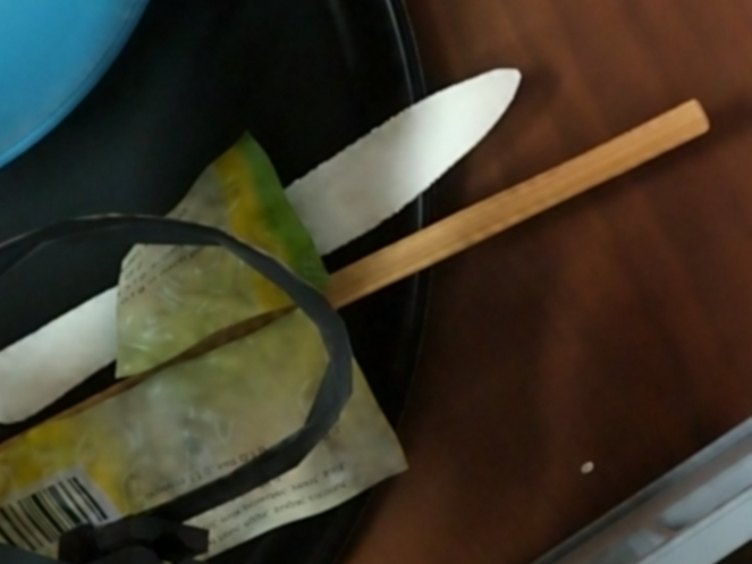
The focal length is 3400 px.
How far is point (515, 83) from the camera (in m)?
0.906
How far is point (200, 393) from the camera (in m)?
0.896
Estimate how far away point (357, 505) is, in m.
0.904
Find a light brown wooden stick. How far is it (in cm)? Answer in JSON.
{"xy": [630, 145], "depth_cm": 90.0}
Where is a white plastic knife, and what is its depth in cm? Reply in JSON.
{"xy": [454, 117], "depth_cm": 90.7}
